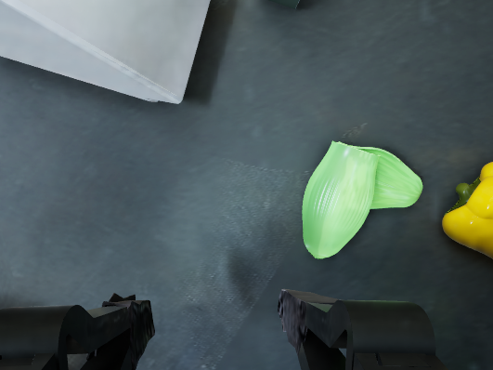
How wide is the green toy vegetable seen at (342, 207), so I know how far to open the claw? It measures about 1.4 inches.
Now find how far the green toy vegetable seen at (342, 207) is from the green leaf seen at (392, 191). I get 1.3 inches.
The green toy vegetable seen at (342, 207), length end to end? Best guess, 2.5 inches.
